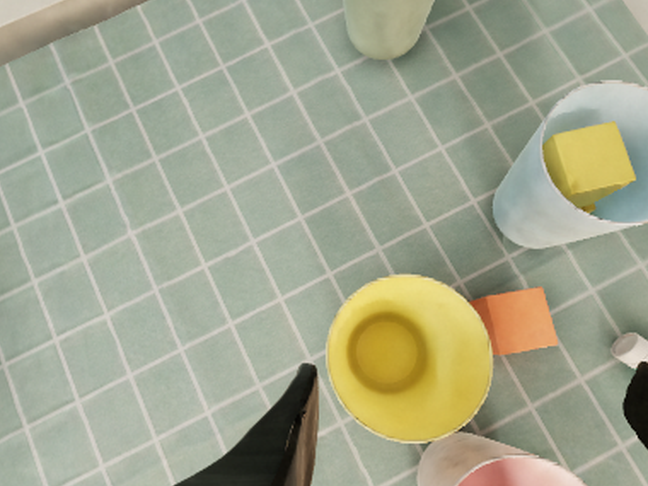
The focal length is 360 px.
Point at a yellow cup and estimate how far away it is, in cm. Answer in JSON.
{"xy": [387, 357], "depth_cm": 24.0}
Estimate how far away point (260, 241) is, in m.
0.260
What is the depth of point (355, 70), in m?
0.278
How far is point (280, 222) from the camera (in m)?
0.262
